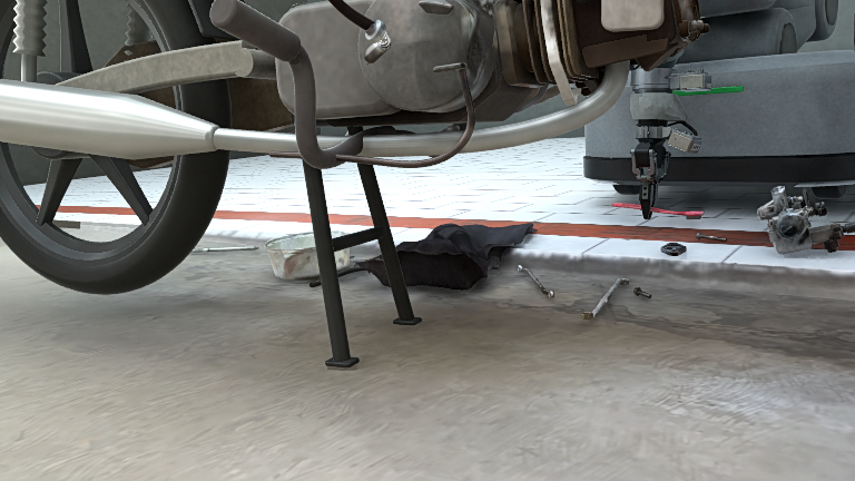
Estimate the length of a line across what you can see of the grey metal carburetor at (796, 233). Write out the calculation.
Actual size: about 8.8 cm
Endpoints: (782, 254), (818, 203)
Size in pixels = sqrt((818 - 782)^2 + (254 - 203)^2) = 62 px
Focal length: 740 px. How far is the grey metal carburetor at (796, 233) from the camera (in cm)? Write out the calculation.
Distance = focal length * actual size / size in pixels = 740 * 8.8 / 62 = 105.0 cm
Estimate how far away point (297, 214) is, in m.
1.79
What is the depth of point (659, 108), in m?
1.24
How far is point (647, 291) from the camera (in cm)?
105.1
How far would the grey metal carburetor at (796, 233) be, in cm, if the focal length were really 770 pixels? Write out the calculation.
Distance = focal length * actual size / size in pixels = 770 * 8.8 / 62 = 109.3 cm
